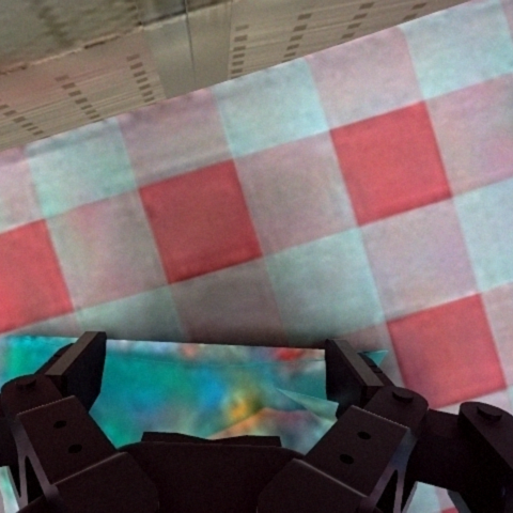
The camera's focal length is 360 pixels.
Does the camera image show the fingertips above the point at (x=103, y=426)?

yes

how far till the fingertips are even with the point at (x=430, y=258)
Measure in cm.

0.8 cm

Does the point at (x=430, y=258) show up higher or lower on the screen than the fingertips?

higher

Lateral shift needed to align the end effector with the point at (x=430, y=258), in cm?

8.7 cm right

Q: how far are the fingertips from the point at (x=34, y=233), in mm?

88 mm

